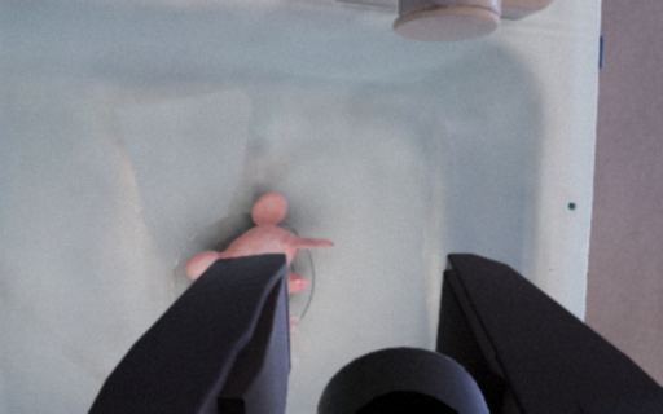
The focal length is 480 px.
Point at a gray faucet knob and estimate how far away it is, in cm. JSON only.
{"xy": [457, 17], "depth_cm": 9.9}
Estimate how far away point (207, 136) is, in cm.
18.7
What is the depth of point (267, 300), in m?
0.070
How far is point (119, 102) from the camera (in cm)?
17.4
